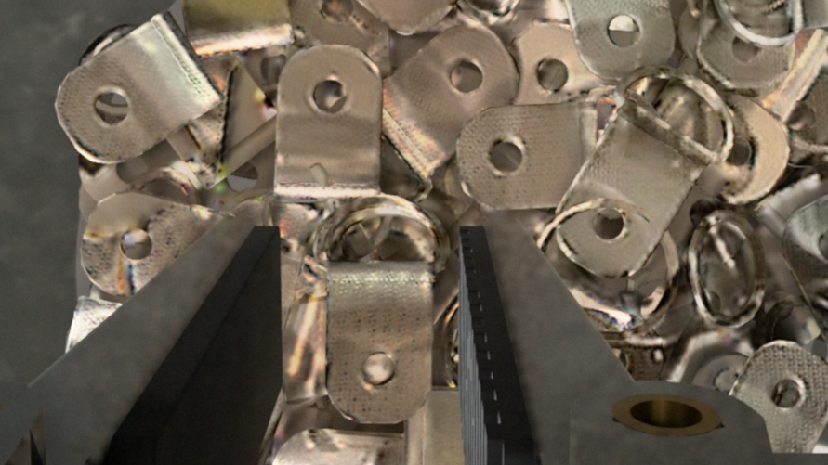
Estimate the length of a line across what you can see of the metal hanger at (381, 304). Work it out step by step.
True size ≈ 3.0 cm
Edges: (381, 194), (381, 423)
Size in pixels = 423 - 194 = 229 px
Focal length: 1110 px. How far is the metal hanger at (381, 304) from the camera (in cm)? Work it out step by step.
Distance = focal length * true size / size in pixels = 1110 * 3.0 / 229 = 14.5 cm
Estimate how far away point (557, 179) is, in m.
0.15
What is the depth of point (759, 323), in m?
0.16
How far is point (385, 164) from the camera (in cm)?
15.6
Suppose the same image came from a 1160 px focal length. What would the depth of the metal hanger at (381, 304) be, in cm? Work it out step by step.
Distance = focal length * true size / size in pixels = 1160 * 3.0 / 229 = 15.2 cm
